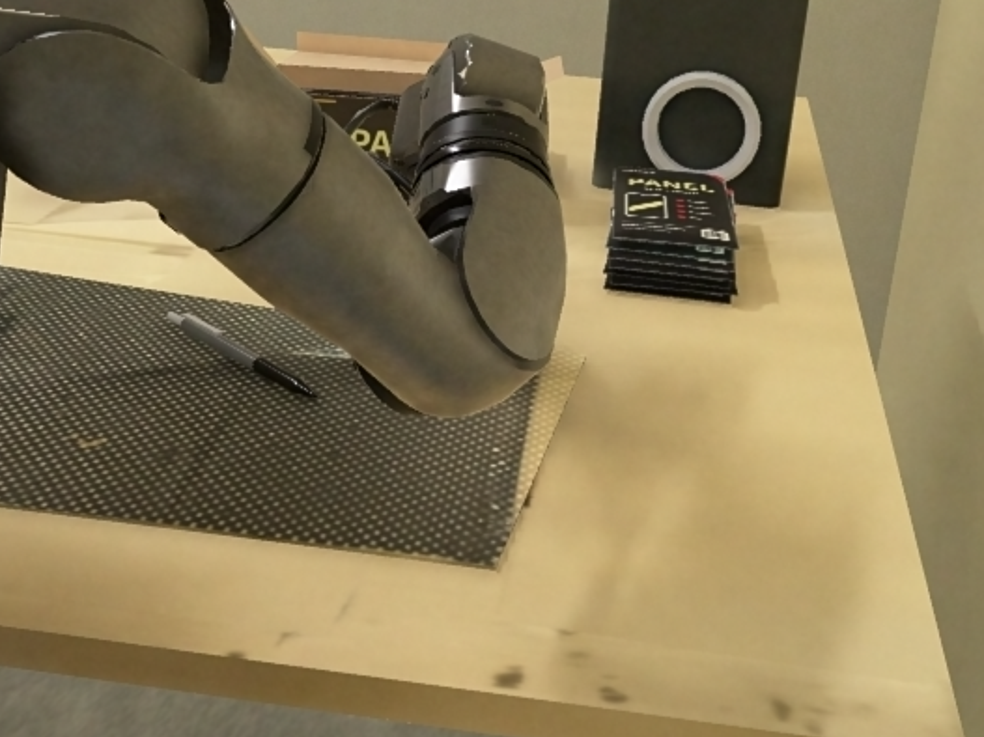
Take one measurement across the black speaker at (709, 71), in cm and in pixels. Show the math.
Real size ≈ 15.7 cm
Opposite edges: (603, 62), (796, 80)
Apparent size = √((796 - 603)² + (80 - 62)²) = 194 px
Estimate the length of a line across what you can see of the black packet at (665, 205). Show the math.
Real size ≈ 8.8 cm
Opposite edges: (612, 201), (731, 212)
Apparent size = √((731 - 612)² + (212 - 201)²) = 120 px
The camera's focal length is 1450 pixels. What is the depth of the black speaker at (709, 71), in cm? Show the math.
Depth = focal length · real size / apparent size = 1450 · 15.7 / 194 = 117.3 cm
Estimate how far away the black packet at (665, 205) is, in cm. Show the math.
Depth = focal length · real size / apparent size = 1450 · 8.8 / 120 = 106.3 cm
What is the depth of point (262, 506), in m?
0.700
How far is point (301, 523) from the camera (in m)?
0.688
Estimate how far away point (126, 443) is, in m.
0.751
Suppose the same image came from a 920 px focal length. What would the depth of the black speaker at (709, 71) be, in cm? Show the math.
Depth = focal length · real size / apparent size = 920 · 15.7 / 194 = 74.5 cm
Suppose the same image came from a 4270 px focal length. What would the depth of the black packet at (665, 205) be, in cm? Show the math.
Depth = focal length · real size / apparent size = 4270 · 8.8 / 120 = 313.1 cm
